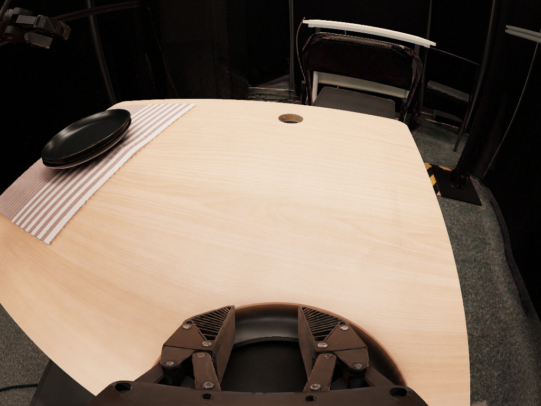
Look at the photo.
Lining the jaws up with the surface at (157, 133) requires a translation of 8.8 inches left and 9.6 inches up.
To bring the jaws onto the surface at (360, 285) vertically in the wrist view, the gripper should travel 0.5 inches up.
For alignment with the surface at (360, 285), the direction of travel is right.
To face the surface at (173, 257) head-on, the hand should translate 4.0 inches left and 1.4 inches up.
